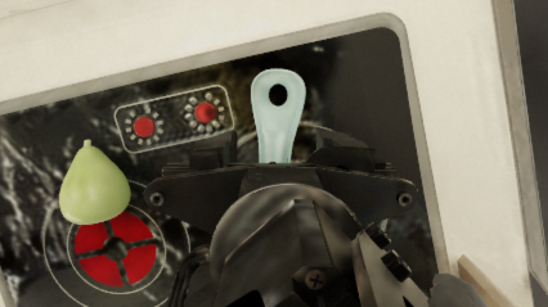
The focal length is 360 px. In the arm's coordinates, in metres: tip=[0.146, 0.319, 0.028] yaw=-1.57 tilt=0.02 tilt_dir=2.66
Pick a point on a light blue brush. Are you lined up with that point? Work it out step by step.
Light blue brush: at (281, 129)
Spot straight below the gripper: (276, 149)
Gap right in the image ≈ 0.003 m
Gap up in the image ≈ 0.011 m
Image right, in the arm's axes = (cos(yaw), sin(yaw)) = (cos(-1.57), sin(-1.57)) = (0.001, -1.000)
Image up, in the arm's axes = (-sin(yaw), cos(yaw)) = (1.000, 0.001)
Move = gap right · image right + gap up · image up = 0.003 · (0.001, -1.000) + 0.011 · (1.000, 0.001) = (0.011, -0.003) m
New position = tip + move = (0.146, 0.319) + (0.011, -0.003) = (0.157, 0.316) m
Distance to move = √(0.011² + (-0.003)²) = 0.011 m
Lined up (within 0.02 m)? 0.011 < 0.02, so yes
